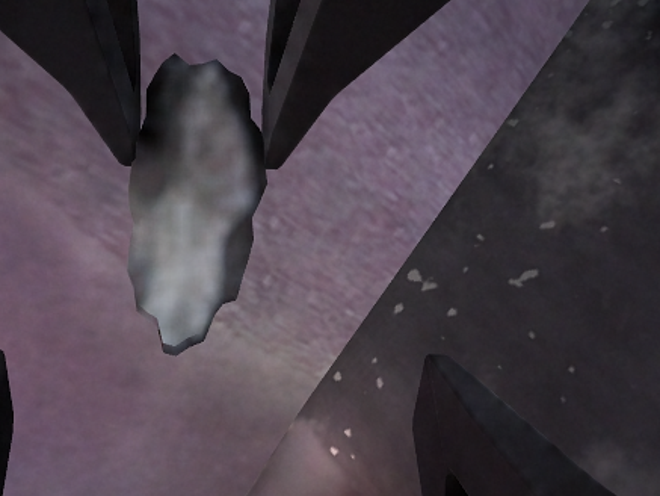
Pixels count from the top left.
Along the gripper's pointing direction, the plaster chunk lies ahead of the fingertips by 37 mm.
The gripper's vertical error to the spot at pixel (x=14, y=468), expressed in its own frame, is 190 mm down.
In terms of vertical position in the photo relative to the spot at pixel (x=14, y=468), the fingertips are further up.
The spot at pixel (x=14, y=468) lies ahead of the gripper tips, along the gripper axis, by 141 mm.
